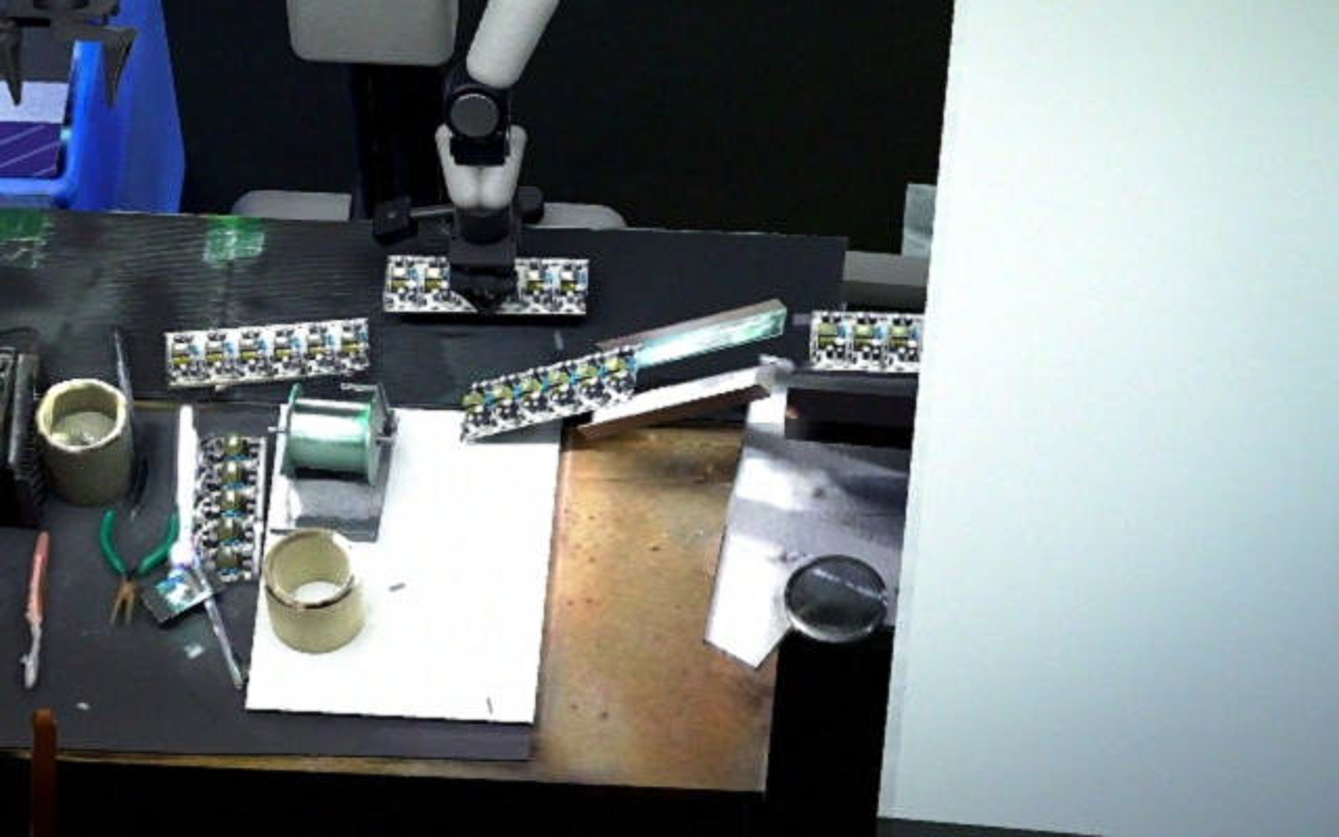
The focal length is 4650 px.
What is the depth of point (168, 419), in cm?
459.4
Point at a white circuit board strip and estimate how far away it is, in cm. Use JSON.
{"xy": [515, 409], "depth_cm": 453.5}
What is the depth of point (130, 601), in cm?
445.9
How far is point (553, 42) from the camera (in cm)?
587.1
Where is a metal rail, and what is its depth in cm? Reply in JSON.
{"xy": [756, 377], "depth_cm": 438.4}
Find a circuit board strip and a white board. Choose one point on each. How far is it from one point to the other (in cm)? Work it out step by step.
Circuit board strip: pixel (235, 501), depth ≈ 451.6 cm
White board: pixel (461, 622), depth ≈ 443.9 cm
Offset in the image plane ≈ 25.1 cm
Depth offset = 451.6 − 443.9 = 7.7 cm
Distance = √(offset in the image plane² + depth offset²) = √(25.1² + 7.7²) = 26.3 cm
